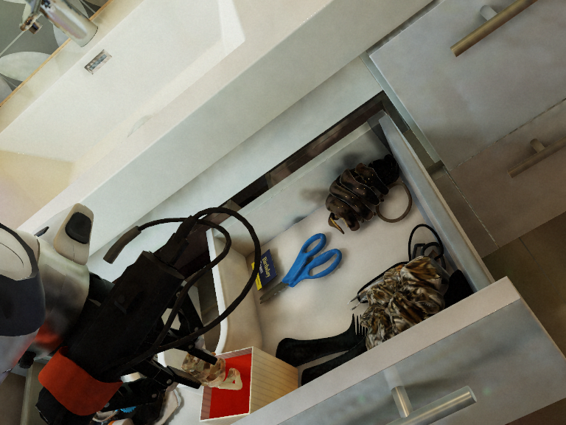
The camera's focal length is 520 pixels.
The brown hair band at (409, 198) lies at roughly 25.4 inches from the camera.
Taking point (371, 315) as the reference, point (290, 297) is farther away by 5.5 inches.
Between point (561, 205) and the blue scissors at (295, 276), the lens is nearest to the blue scissors at (295, 276).
